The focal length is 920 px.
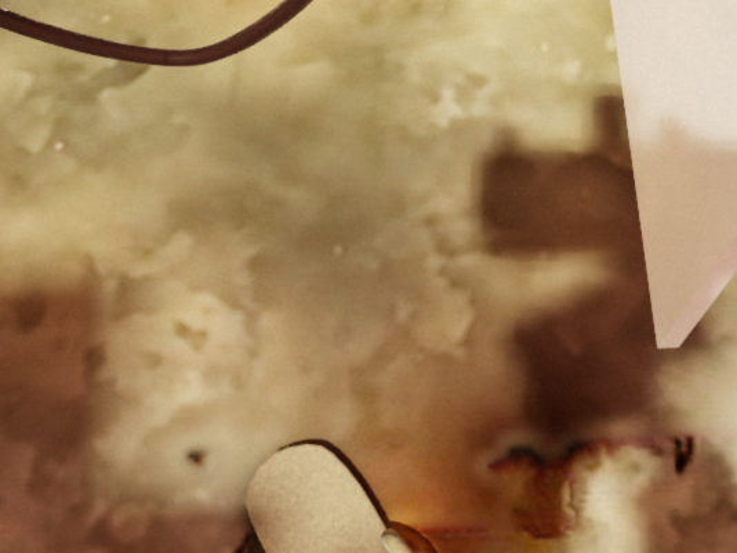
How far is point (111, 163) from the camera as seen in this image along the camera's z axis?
76.2 cm

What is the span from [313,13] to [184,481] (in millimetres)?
417

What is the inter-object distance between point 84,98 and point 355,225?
26.5 cm

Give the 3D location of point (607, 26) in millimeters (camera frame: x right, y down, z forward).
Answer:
(204, -213, 781)

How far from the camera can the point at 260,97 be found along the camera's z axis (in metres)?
0.778

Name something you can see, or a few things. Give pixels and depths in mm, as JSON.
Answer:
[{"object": "black power cord", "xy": [273, 24], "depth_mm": 274}, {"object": "beige flip-flop", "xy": [312, 494], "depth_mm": 628}]

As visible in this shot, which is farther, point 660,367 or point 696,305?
point 660,367

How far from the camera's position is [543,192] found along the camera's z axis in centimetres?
72.4

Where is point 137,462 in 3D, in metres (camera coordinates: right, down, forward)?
(-0.167, 0.135, 0.661)

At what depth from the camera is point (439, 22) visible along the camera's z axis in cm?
79.5

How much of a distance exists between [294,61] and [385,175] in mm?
138

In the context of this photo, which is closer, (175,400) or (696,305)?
(696,305)

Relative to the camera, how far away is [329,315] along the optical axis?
69.6 centimetres

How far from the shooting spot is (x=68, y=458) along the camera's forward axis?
0.666 m

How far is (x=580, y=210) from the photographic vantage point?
715 mm

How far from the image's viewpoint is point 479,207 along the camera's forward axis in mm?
722

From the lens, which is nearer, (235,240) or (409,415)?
(409,415)

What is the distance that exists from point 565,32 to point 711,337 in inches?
11.42
